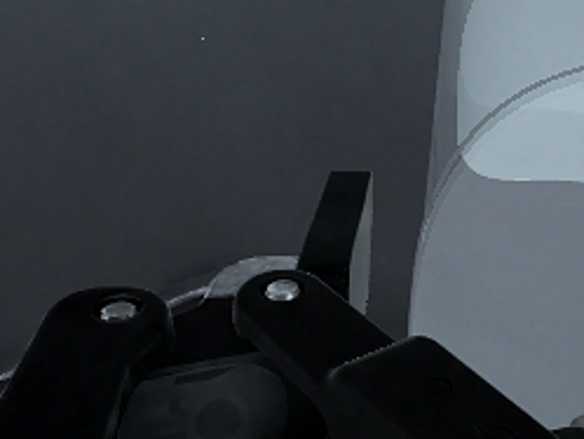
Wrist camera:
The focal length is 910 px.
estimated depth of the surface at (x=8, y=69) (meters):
0.368
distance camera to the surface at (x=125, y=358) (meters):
0.104
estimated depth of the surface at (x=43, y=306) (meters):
0.416
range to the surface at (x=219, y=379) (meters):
0.112
